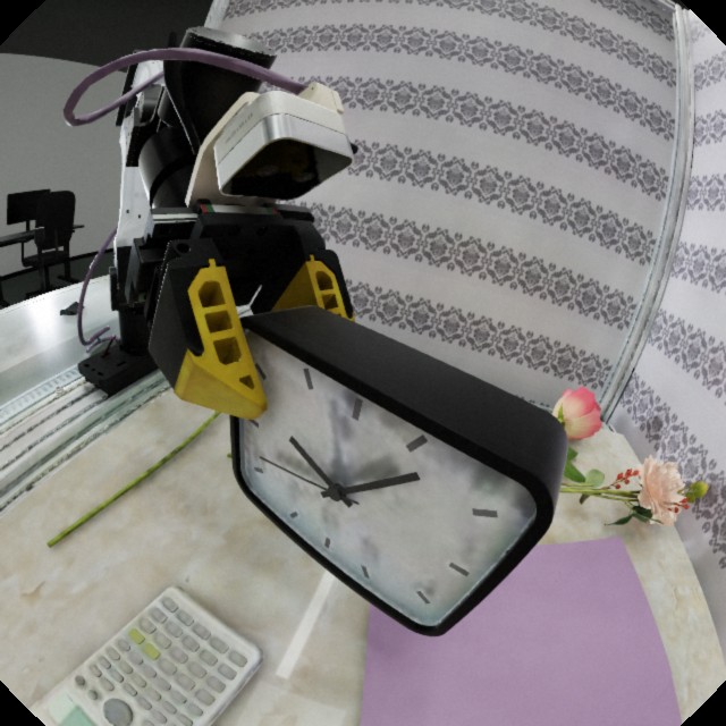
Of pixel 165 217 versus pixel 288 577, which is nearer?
pixel 165 217

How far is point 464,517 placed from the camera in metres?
0.093

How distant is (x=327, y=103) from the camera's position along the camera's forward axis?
0.385 feet

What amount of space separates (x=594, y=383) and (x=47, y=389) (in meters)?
0.928

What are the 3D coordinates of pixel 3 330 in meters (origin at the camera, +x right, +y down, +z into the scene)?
(-0.706, -0.064, 0.374)

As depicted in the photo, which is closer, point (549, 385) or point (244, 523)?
point (244, 523)

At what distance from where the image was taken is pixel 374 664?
149 millimetres

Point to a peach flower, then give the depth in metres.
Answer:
(656, 480), 0.233 metres

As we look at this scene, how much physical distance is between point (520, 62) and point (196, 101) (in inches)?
23.46

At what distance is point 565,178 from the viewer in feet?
1.448

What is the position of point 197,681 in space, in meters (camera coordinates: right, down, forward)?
(-0.093, 0.180, 0.108)

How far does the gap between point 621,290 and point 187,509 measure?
725 mm

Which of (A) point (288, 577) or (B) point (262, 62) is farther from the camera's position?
(A) point (288, 577)

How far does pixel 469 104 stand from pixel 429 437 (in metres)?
0.606

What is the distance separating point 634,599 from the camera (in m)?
0.172

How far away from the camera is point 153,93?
0.165 metres

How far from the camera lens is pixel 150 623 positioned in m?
0.129

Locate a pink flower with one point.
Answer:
(575, 421)

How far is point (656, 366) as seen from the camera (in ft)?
1.396
